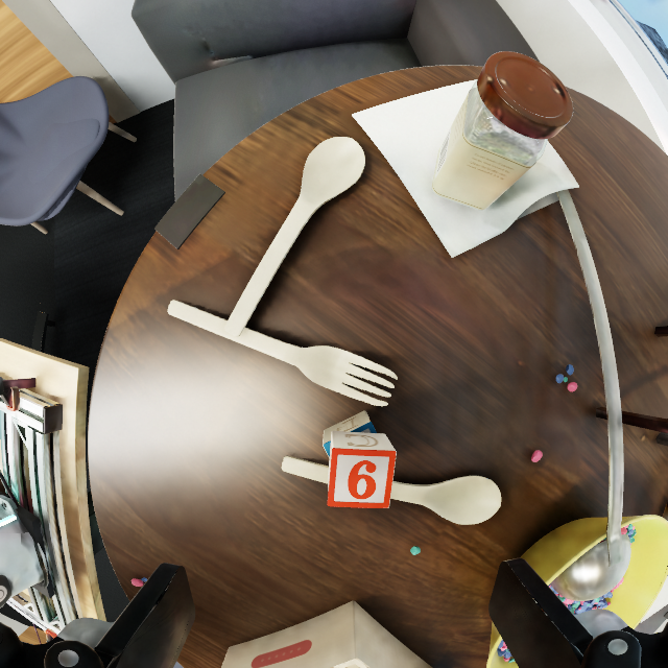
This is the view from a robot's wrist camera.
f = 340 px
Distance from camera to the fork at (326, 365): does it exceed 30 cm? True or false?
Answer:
False
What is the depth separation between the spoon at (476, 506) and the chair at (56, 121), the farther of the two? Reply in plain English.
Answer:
By about 70.4 cm.
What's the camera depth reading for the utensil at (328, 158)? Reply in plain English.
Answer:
It's roughly 20.8 cm from the lens.
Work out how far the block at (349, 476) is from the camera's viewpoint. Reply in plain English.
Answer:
It's 14.5 cm away.
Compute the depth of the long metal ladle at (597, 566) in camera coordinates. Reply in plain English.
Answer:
Looks like 12.9 cm.
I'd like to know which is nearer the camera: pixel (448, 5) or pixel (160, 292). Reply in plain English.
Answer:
Pixel (160, 292).
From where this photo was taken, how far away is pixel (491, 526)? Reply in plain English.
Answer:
Maybe 20.3 cm.
